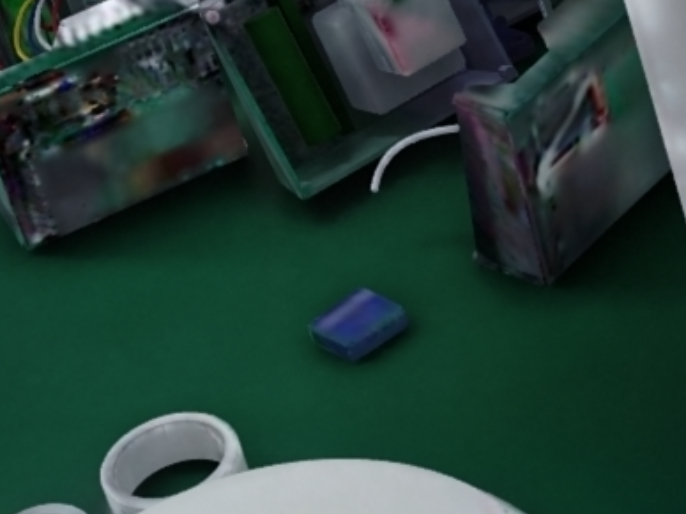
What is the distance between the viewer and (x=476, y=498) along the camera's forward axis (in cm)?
176.4

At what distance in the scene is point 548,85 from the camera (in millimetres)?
1861

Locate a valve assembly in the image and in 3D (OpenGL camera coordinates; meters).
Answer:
(313, 32), at (-0.011, 0.081, -1.978)

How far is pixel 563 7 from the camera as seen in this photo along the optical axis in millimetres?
1887

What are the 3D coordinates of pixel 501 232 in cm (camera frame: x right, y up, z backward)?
(5.5, 0.9, -189.3)

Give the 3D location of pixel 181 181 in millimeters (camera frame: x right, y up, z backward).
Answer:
(-59, 28, -1996)

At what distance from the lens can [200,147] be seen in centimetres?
199.0

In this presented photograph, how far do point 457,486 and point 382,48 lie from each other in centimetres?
22.8

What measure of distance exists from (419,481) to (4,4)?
0.348 metres

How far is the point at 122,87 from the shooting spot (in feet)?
6.437

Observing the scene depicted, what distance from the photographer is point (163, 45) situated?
1957mm

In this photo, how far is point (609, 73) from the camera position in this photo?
6.186ft

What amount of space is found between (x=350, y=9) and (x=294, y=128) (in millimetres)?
54

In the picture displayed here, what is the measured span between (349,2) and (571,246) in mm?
126

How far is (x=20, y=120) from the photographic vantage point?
1954 millimetres
